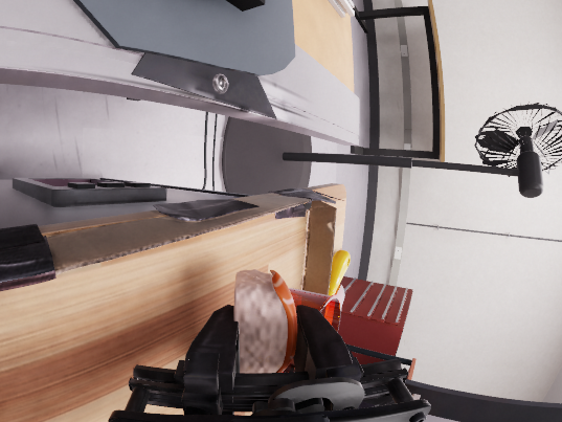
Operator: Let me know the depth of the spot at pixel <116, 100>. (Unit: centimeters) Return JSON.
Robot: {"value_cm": 55.5}
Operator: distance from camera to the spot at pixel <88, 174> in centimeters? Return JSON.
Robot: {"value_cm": 52.6}
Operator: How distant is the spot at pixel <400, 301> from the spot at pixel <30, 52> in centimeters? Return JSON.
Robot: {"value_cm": 191.0}
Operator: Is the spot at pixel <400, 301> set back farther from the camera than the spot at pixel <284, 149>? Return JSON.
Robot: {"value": true}
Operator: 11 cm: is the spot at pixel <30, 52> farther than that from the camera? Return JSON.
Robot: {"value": false}
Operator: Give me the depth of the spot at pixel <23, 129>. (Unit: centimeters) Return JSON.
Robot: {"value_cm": 37.7}
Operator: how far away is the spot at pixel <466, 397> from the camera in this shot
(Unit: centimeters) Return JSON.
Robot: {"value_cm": 21.5}
